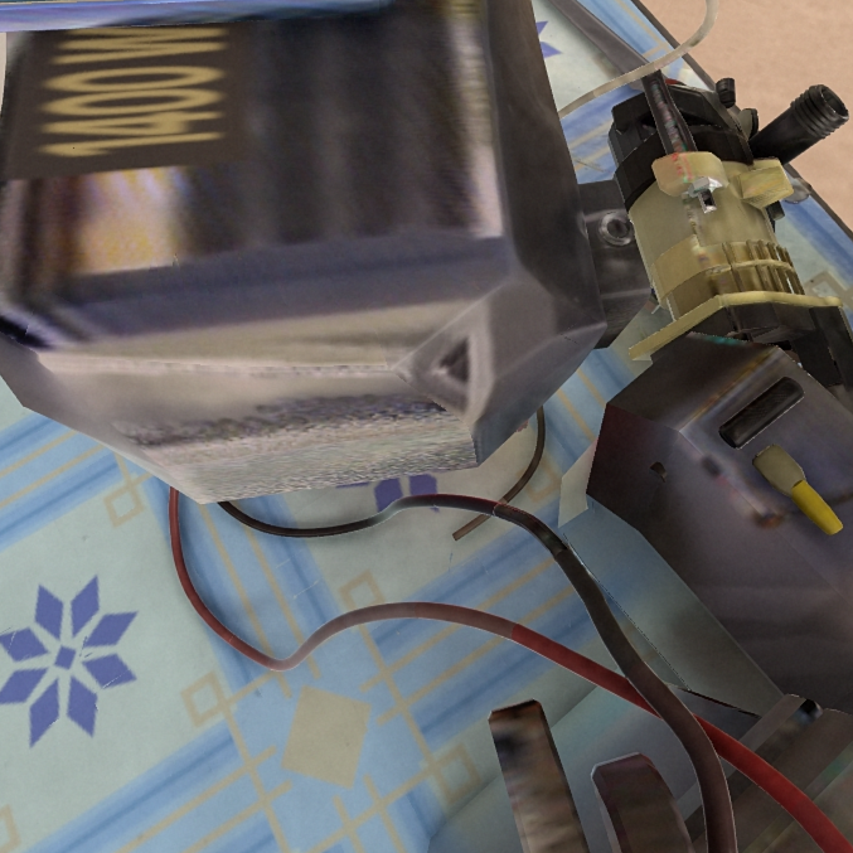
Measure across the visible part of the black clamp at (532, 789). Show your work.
True size ~ 1.1 cm
Endpoints: (509, 797), (566, 779)
Apparent size = sqrt((566 - 509)**2 + (797 - 779)**2) = 60 px
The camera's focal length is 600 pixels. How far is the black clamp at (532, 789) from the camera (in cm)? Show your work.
Depth = focal length * true size / apparent size = 600 * 1.1 / 60 = 11.0 cm
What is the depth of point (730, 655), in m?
0.202
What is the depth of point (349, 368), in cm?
13.4
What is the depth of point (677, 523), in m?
0.188
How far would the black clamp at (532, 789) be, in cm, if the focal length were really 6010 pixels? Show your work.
Depth = focal length * true size / apparent size = 6010 * 1.1 / 60 = 110.2 cm
